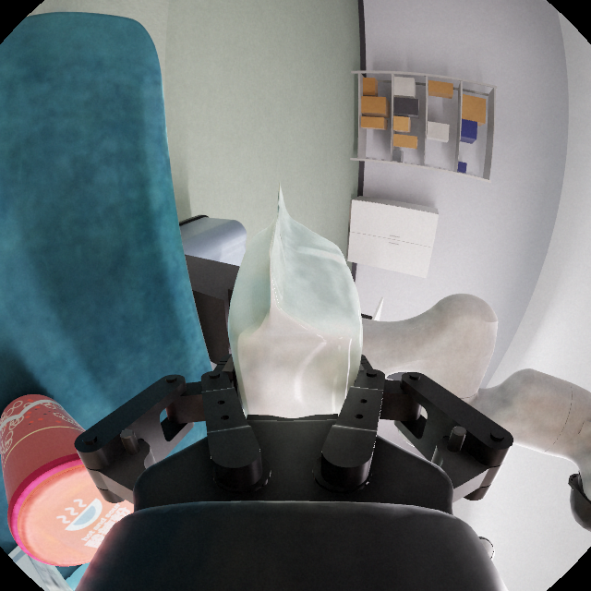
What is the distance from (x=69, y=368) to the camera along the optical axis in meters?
0.183

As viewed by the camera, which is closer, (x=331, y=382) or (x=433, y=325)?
(x=331, y=382)

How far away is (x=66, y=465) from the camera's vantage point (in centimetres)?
8.9

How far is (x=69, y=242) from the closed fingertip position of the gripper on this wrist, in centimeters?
21.0

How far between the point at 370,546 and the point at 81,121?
281 mm

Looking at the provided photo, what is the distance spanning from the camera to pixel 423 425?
96mm

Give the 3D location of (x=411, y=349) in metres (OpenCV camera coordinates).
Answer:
(0.149, 0.069, 0.317)

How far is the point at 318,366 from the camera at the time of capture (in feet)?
0.328

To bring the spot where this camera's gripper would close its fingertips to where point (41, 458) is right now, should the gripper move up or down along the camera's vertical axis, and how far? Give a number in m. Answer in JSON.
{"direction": "down", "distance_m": 0.058}

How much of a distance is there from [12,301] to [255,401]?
8.32 inches

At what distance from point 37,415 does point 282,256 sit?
0.220m

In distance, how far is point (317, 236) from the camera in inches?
6.88

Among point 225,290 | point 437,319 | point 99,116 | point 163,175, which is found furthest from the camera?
point 225,290

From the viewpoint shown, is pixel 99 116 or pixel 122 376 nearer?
pixel 99 116

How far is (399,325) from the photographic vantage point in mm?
353

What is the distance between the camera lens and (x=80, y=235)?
17.6cm

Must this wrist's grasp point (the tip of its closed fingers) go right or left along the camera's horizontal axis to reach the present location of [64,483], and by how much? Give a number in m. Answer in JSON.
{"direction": "left", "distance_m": 0.132}

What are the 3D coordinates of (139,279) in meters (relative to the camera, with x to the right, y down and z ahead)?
(-0.164, -0.017, 0.248)

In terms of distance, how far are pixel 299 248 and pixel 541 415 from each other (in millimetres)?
360

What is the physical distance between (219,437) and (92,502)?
0.517 feet

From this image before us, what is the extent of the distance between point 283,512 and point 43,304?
24.9cm

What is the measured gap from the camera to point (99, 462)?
0.053 meters

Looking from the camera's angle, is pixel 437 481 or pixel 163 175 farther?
pixel 163 175

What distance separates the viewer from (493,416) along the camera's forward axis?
0.258 meters

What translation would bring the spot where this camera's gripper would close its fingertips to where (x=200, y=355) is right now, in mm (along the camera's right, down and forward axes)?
(-137, 49, 215)

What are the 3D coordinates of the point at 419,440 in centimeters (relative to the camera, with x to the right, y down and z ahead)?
(4.9, 5.7, 8.7)

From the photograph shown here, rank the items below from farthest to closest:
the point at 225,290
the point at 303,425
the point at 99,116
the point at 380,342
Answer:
1. the point at 225,290
2. the point at 380,342
3. the point at 99,116
4. the point at 303,425
